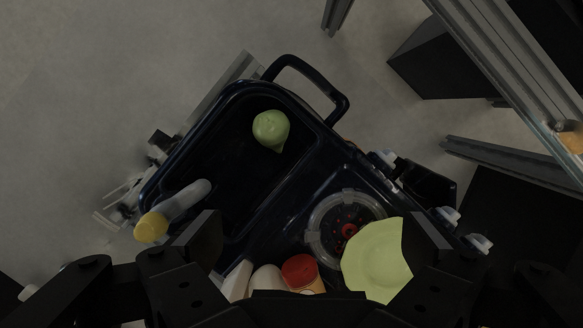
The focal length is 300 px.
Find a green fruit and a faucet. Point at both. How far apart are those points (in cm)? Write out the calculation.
Green fruit: pixel (266, 125), depth ≈ 26.9 cm
Faucet: pixel (161, 214), depth ≈ 25.3 cm
Offset in the image plane ≈ 11.5 cm
Depth offset = 26.9 − 25.3 = 1.6 cm
Distance = √(offset in the image plane² + depth offset²) = √(11.5² + 1.6²) = 11.6 cm
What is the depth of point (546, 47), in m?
0.328
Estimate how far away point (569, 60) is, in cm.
31.8
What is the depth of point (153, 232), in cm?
24.0
